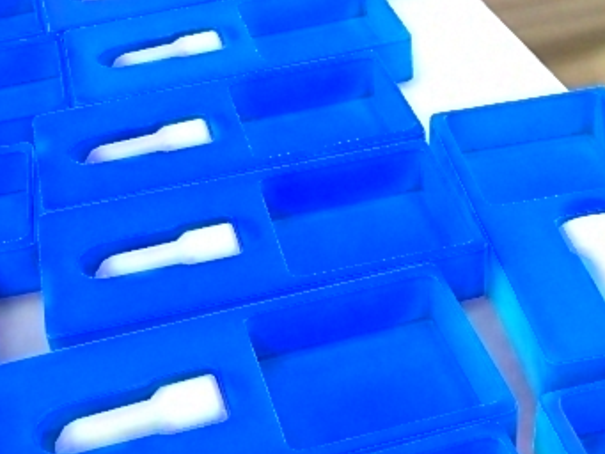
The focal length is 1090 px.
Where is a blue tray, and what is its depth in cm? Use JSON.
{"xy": [316, 15], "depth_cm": 57.7}
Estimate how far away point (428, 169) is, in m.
0.447
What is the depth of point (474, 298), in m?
0.411
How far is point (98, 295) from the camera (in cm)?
39.6
